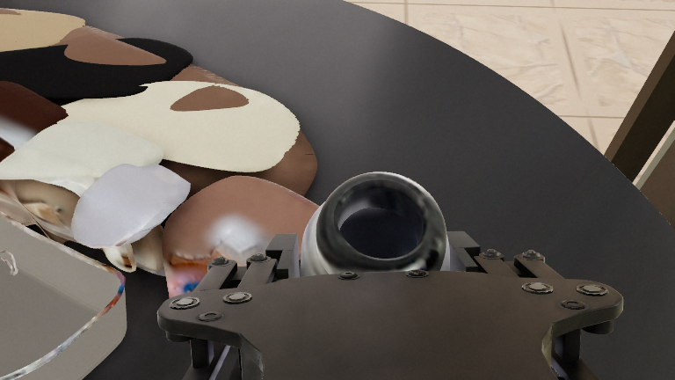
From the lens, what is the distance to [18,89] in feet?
1.165

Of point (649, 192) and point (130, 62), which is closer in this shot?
point (130, 62)

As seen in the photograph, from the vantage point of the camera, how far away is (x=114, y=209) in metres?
0.298

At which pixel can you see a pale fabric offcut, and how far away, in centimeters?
(152, 196), 30.2 centimeters

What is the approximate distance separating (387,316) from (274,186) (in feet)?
0.789

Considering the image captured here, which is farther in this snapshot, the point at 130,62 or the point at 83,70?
the point at 130,62

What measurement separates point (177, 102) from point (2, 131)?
0.103 metres

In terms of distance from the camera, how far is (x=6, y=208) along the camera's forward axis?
0.357 metres

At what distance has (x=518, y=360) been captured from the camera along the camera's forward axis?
90 mm

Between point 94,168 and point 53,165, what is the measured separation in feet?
0.076

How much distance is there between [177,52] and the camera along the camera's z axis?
45.7 cm

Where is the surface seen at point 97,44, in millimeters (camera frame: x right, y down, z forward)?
(-173, -105, 432)

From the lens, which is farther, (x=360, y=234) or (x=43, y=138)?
(x=43, y=138)

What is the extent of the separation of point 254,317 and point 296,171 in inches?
10.79

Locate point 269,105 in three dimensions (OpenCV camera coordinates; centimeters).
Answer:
(-4.7, -5.8, 41.7)

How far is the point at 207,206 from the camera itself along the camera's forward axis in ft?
1.084

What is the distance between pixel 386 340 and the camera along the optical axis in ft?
0.321

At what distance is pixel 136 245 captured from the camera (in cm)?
32.6
